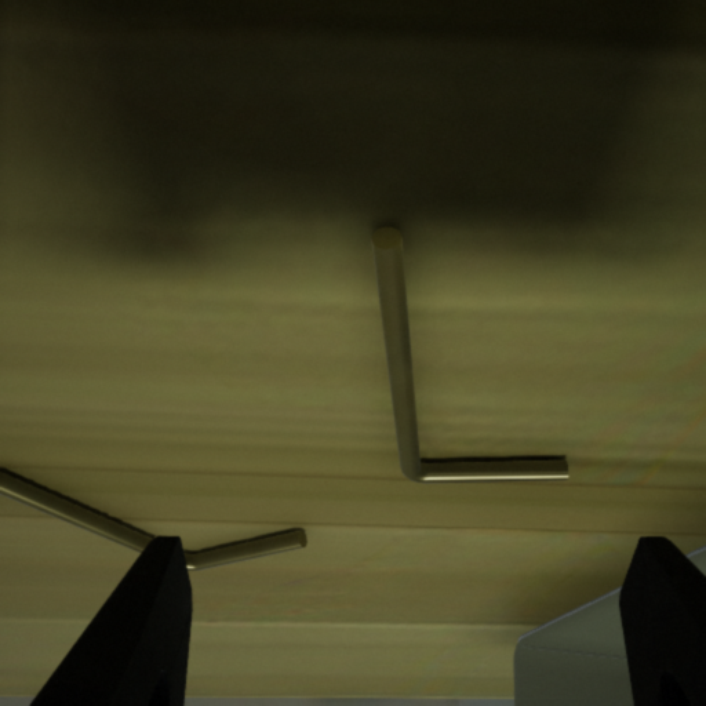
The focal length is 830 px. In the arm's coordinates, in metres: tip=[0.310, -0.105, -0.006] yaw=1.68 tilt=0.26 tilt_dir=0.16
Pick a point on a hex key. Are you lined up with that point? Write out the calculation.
Hex key: pixel (526, 470)
Spot straight below the gripper: (393, 296)
Error right in the image ≈ 0.031 m
Error up in the image ≈ -0.064 m
Image right, in the arm's axes = (cos(yaw), sin(yaw)) = (cos(1.68), sin(1.68)) = (-0.109, 0.994)
Image up, in the arm's axes = (-sin(yaw), cos(yaw)) = (-0.994, -0.109)
Move = error right × image right + error up × image up = 0.031 × (-0.109, 0.994) + (-0.064) × (-0.994, -0.109) = (0.060, 0.038) m
Goal = tip + move = (0.310, -0.105) + (0.060, 0.038) = (0.370, -0.067) m
Distance to move = √(0.060² + 0.038²) = 0.071 m
Lined up (within 0.02 m)? 0.071 ≥ 0.02, so no
